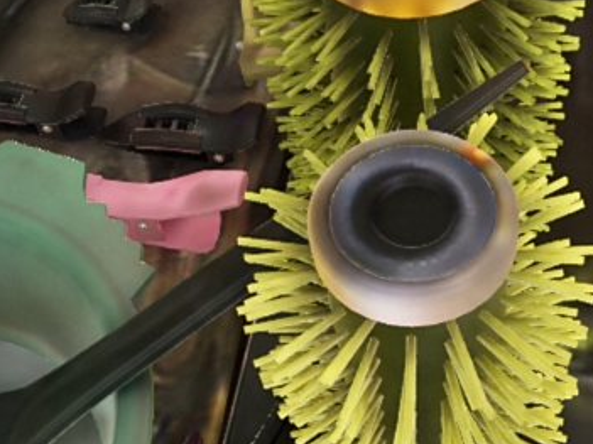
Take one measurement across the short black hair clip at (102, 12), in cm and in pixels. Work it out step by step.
Real size ≈ 3.4 cm
Edge pixels: (62, 14), (163, 10)
Apparent size = √((163 − 62)² + (14 − 10)²) = 101 px
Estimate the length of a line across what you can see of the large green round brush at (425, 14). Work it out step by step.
Real size ≈ 5.4 cm
Edge pixels: (260, 34), (544, 0)
Apparent size = √((544 − 260)² + (34 − 0)²) = 286 px
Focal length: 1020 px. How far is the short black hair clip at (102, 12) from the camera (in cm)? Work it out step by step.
Depth = focal length × real size / apparent size = 1020 × 3.4 / 101 = 34.3 cm
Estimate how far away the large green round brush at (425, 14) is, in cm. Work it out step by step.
Depth = focal length × real size / apparent size = 1020 × 5.4 / 286 = 19.3 cm
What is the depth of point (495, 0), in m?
0.193
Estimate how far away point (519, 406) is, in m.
0.155
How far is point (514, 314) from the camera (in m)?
0.182
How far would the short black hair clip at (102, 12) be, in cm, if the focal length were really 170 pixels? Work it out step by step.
Depth = focal length × real size / apparent size = 170 × 3.4 / 101 = 5.7 cm
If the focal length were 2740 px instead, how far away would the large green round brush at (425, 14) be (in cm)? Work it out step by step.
Depth = focal length × real size / apparent size = 2740 × 5.4 / 286 = 51.7 cm
